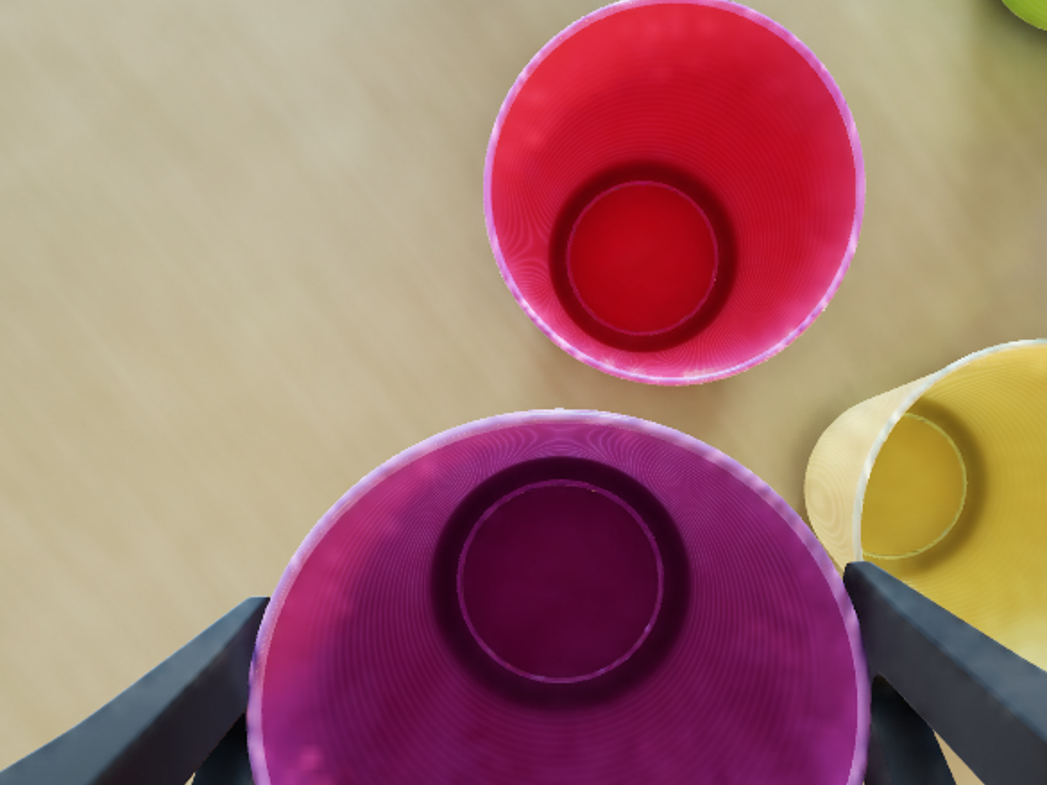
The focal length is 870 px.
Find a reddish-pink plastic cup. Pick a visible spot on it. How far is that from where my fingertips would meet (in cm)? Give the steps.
Where the fingertips would meet: at (559, 615), depth ~ 11.7 cm
Reddish-pink plastic cup: at (663, 145), depth ~ 23.7 cm
Forward = object depth - fingertip depth = 23.7 - 11.7 = 12.0 cm
Right of the fingertips ~ 2.5 cm
Down from the fingertips ~ -11.0 cm
Total distance = sqrt(forward**2 + right**2 + down**2) = sqrt(12.0**2 + 2.5**2 + (-11.0)**2) = 16.5 cm
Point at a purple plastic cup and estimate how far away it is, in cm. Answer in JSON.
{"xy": [643, 692], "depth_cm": 18.1}
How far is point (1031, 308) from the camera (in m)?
0.256
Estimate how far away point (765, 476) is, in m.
0.260
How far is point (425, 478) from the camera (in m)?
0.127
